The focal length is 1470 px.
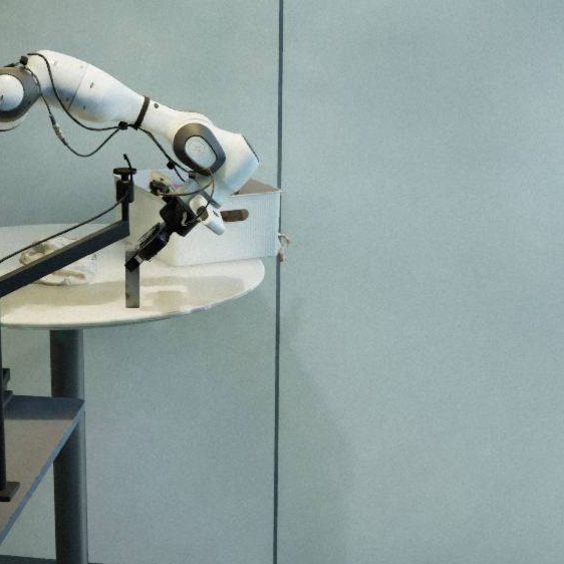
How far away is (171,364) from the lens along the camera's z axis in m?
4.15

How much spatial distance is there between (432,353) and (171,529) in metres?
0.94

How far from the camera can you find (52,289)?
3.20 m

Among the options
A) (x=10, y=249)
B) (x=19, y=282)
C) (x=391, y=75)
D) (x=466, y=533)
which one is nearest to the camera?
(x=19, y=282)

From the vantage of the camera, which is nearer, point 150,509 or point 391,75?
point 391,75

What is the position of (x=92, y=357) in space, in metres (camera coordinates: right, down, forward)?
(-0.537, 0.215, 4.187)

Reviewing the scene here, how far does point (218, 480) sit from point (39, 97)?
1635 mm

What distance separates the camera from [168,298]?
314.6cm

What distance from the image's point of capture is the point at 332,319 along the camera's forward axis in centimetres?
403.8

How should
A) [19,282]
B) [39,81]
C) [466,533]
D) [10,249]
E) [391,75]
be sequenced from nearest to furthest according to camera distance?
[19,282] < [39,81] < [10,249] < [391,75] < [466,533]

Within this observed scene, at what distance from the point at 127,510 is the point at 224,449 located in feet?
1.17

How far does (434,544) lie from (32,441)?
63.63 inches

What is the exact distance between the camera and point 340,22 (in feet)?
12.55

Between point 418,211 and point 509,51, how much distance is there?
0.48 m

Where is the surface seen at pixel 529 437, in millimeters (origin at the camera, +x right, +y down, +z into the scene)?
(678, 425, 4030)

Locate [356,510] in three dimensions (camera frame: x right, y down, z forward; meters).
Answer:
(0.212, 0.647, 4.172)

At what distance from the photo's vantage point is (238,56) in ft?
12.78

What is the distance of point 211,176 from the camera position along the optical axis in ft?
9.61

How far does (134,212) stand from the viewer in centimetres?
356.4

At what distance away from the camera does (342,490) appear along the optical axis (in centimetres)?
416.3

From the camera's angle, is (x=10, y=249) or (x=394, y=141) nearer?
(x=10, y=249)

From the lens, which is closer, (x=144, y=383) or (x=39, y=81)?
(x=39, y=81)

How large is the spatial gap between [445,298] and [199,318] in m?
0.69
